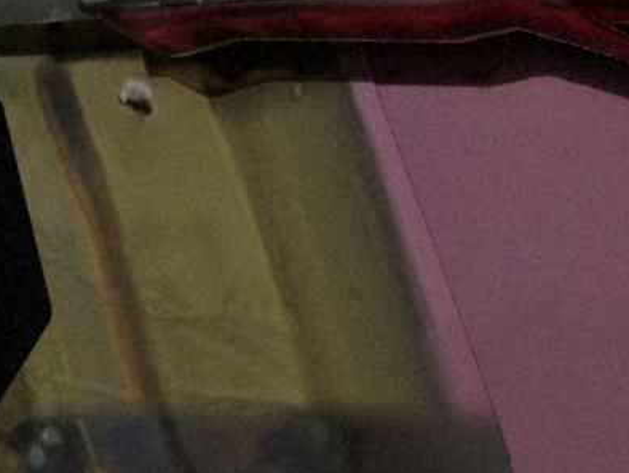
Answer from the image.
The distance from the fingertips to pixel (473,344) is 10.5 centimetres.
